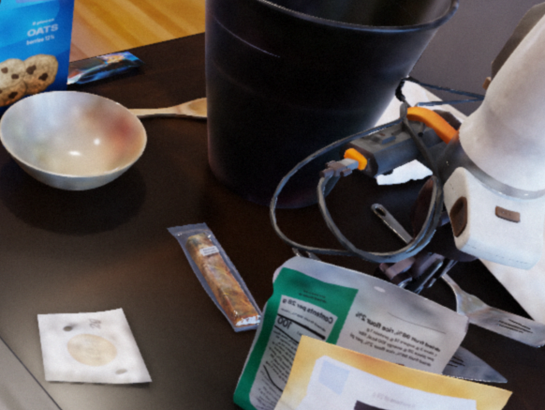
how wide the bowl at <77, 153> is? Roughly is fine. 16 centimetres
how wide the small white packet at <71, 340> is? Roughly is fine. 9 centimetres
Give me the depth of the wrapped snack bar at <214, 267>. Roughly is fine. 76 centimetres
